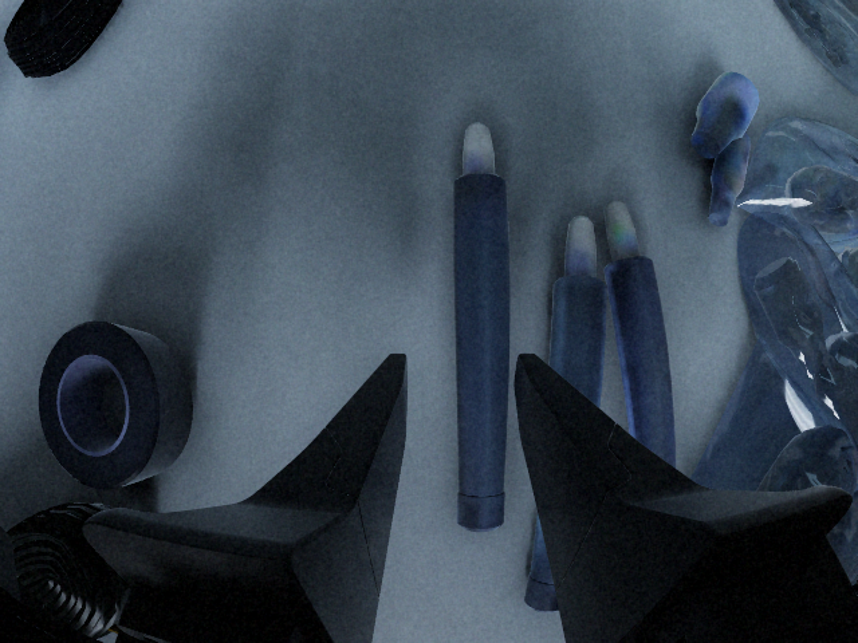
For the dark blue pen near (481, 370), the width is fifteen millimetres.
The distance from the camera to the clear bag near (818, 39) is one hundred seventy-one millimetres.
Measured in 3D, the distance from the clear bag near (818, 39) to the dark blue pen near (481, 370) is three hundred thirty-two millimetres.
